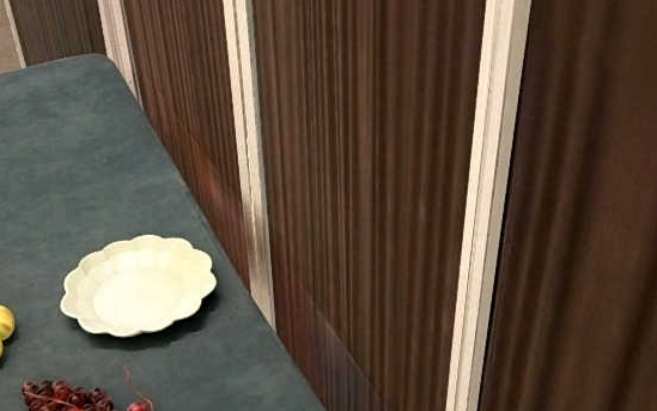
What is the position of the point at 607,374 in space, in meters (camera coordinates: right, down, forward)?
(0.187, 0.113, 0.576)

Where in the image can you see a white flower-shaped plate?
(131,295)

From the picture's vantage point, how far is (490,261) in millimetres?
653

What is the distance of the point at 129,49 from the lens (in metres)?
1.63

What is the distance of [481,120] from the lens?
24.45 inches

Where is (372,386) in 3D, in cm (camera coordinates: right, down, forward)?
(5.5, 22.5, 105.1)

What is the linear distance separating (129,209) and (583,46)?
735 millimetres

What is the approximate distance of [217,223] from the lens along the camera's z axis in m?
1.49

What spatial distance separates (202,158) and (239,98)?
29.9 cm

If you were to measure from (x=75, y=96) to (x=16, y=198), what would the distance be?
28.4 cm

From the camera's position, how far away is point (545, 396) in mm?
653

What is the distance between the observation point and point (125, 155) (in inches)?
47.60

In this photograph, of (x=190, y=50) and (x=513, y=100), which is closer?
(x=513, y=100)

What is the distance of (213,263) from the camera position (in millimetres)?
1009

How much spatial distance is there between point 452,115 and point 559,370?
8.44 inches

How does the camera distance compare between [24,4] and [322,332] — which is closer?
[322,332]

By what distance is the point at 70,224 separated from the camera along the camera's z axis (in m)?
1.08

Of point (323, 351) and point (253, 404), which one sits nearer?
point (253, 404)
